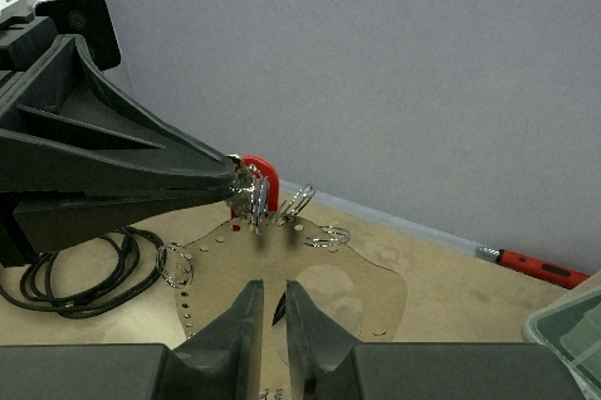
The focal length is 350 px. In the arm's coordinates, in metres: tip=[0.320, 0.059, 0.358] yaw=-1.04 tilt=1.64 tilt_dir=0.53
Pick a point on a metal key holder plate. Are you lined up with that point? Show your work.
Metal key holder plate: at (237, 262)
Where the gripper would land if it went straight down: below the image
Offset right in the image ≈ -0.017 m
Offset up in the image ≈ 0.013 m
Image right, in the arm's axes = (cos(yaw), sin(yaw)) = (cos(-1.04), sin(-1.04)) = (0.506, -0.862)
Image up, in the arm's axes = (-sin(yaw), cos(yaw)) = (0.862, 0.506)
Move = offset right * image right + offset up * image up = -0.017 * (0.506, -0.862) + 0.013 * (0.862, 0.506) = (0.003, 0.021) m
Target = tip + move = (0.320, 0.059) + (0.003, 0.021) = (0.323, 0.080) m
Distance to move = sqrt(0.003^2 + 0.021^2) = 0.021 m
Lined up (within 0.02 m)? 0.021 >= 0.02, so no
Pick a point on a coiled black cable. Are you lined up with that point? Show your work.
Coiled black cable: at (104, 288)
Where the gripper would land if it went straight down: below the image
Offset right in the image ≈ -0.237 m
Offset up in the image ≈ 0.199 m
Image right, in the arm's axes = (cos(yaw), sin(yaw)) = (cos(-1.04), sin(-1.04)) = (0.506, -0.862)
Image up, in the arm's axes = (-sin(yaw), cos(yaw)) = (0.862, 0.506)
Move = offset right * image right + offset up * image up = -0.237 * (0.506, -0.862) + 0.199 * (0.862, 0.506) = (0.052, 0.305) m
Target = tip + move = (0.320, 0.059) + (0.052, 0.305) = (0.372, 0.364) m
Distance to move = sqrt(0.052^2 + 0.305^2) = 0.309 m
Lined up (within 0.02 m)? 0.309 >= 0.02, so no
